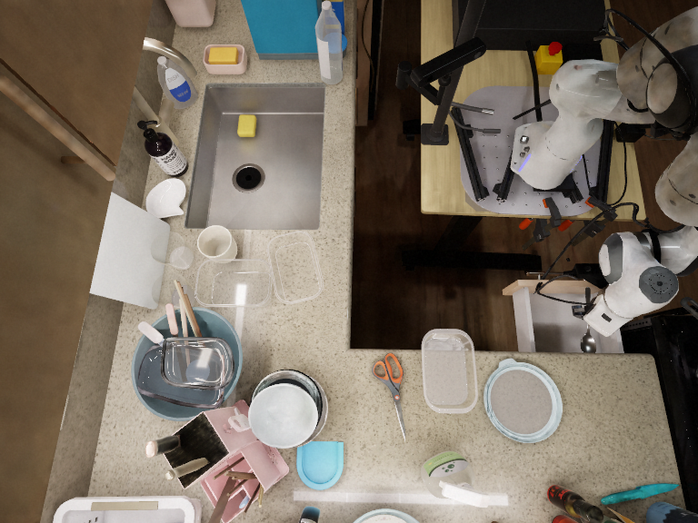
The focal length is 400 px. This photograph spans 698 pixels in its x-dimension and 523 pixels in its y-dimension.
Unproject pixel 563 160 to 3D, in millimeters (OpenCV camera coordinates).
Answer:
(567, -268, 1048)

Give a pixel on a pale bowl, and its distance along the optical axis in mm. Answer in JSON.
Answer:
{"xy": [291, 420], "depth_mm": 942}

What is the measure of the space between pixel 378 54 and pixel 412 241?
0.91 metres

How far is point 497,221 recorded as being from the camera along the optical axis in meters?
2.07

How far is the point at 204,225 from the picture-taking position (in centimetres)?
130.5

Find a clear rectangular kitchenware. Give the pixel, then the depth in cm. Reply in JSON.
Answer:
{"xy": [212, 361], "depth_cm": 93.2}

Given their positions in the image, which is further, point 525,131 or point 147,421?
point 525,131

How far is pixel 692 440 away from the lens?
2.981 feet

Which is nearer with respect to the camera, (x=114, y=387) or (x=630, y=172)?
(x=114, y=387)

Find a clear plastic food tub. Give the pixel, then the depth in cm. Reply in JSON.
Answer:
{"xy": [438, 346], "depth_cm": 103.4}

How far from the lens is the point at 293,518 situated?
926 millimetres

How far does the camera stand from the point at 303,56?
131.9 centimetres

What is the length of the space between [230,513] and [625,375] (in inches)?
39.23

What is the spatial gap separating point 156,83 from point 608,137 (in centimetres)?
143.7

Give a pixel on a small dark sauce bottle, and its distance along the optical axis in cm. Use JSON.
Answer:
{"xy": [558, 495], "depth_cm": 88.0}

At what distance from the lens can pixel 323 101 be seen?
1385mm

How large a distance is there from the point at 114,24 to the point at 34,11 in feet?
0.48

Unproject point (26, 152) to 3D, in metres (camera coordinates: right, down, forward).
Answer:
(-0.321, -0.108, 0.394)

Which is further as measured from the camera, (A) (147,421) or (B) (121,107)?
(A) (147,421)

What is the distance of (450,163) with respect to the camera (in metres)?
1.26

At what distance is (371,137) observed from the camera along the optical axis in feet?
7.33
